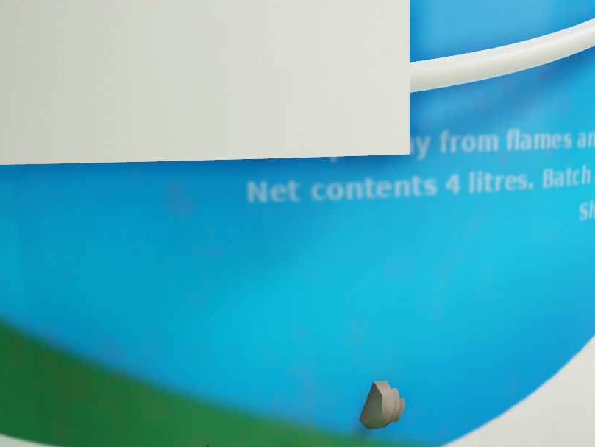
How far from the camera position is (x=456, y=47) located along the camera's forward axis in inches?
3.06

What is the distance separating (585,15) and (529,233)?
1.24 inches

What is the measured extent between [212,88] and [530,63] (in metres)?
0.038

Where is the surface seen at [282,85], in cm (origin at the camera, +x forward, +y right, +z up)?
(6.7, -0.1, 1.5)

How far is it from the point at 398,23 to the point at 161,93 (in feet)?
0.088

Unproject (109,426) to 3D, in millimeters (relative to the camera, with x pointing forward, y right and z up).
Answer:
(86, -27, -29)

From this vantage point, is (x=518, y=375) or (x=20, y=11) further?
(x=518, y=375)

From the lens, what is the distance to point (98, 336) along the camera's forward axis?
0.275 ft

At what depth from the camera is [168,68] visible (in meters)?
0.066

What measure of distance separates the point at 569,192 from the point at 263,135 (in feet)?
0.161

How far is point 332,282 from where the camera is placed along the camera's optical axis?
7.9 cm

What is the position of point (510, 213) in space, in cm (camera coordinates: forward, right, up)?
(8.3, 3.0, 0.1)

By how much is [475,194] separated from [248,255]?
32 mm

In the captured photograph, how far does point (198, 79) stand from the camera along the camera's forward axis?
66 mm

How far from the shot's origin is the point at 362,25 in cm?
6.7

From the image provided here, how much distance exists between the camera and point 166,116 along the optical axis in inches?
2.63

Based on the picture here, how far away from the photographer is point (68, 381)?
0.087m

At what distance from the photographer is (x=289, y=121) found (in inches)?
2.65

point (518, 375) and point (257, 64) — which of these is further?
point (518, 375)
